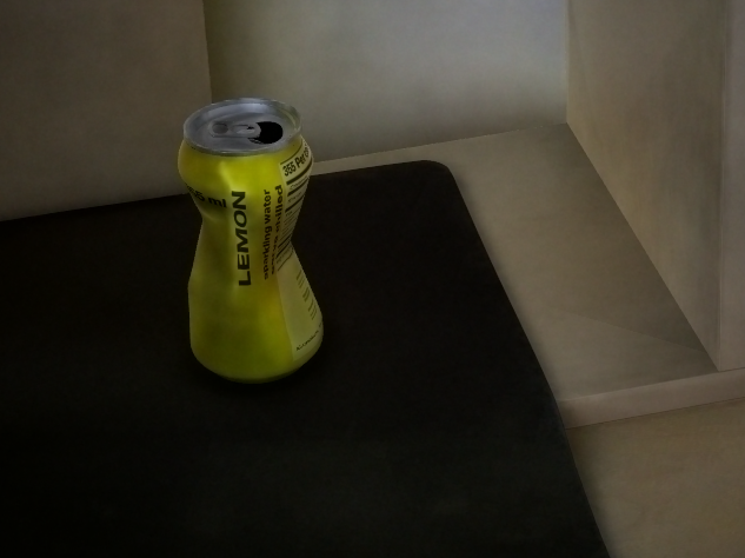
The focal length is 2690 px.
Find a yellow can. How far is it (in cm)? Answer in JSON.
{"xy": [268, 166], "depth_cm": 118.2}
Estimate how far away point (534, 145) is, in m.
1.43
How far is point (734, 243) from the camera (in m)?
1.20
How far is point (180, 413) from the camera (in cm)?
122.1
